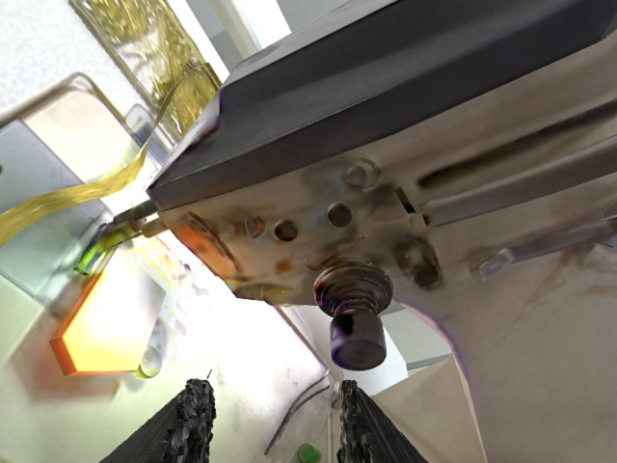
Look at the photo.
Q: Need depth of the dark knob at (356, 349) from the camera.
(a) 1.7 cm
(b) 5.9 cm
(c) 3.1 cm
(d) 11.1 cm
A: (d)
Q: What's the distance to point (332, 101) from the camera position?
(a) 10.7 cm
(b) 7.5 cm
A: (a)
Q: How much more distant from the viewpoint is point (280, 380) than point (91, 169)?
(a) 2.2 cm
(b) 1.0 cm
(c) 4.7 cm
(d) 10.1 cm
A: (d)
Q: Point (521, 107) and point (180, 377): which one is nearer to the camera?
(a) point (521, 107)
(b) point (180, 377)
A: (a)
Q: Guess how far point (581, 68) is from the lens.
(a) 1.2 cm
(b) 4.7 cm
(c) 2.4 cm
(d) 9.3 cm
A: (d)
Q: I'd like the distance from the camera to point (599, 358).
(a) 7.0 cm
(b) 14.7 cm
A: (b)
Q: how far is point (599, 358) from the dark knob at (356, 349) in real life
(a) 18.1 cm
(b) 31.4 cm
(c) 10.4 cm
A: (c)
